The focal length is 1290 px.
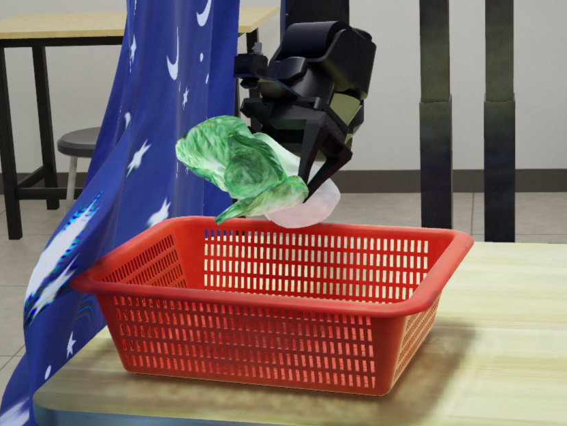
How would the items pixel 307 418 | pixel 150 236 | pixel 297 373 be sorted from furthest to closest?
1. pixel 150 236
2. pixel 297 373
3. pixel 307 418

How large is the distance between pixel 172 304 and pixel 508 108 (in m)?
0.713

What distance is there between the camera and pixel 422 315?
1.268 m

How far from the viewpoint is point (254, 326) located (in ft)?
4.577

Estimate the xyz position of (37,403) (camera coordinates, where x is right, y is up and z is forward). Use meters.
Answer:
(-0.234, -0.181, 1.229)

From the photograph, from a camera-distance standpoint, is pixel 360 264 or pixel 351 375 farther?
pixel 360 264

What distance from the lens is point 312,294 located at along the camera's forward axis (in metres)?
1.415

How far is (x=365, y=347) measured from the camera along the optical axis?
117.7 cm

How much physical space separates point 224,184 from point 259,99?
0.113 meters

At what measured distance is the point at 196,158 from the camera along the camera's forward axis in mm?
1315

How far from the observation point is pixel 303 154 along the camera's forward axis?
129.7cm

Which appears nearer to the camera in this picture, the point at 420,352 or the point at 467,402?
the point at 467,402

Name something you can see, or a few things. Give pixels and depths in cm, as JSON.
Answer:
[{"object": "red plastic basket", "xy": [172, 304], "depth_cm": 140.4}, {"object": "cabbage", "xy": [225, 160], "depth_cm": 134.3}]

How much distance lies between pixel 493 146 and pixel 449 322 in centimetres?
57.5

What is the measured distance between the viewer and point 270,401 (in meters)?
1.209

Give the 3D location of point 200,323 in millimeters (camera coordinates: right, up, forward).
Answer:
(-78, -104, 1223)

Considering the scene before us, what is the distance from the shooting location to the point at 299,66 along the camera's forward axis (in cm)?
134.5

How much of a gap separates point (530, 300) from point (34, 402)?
56.9 cm
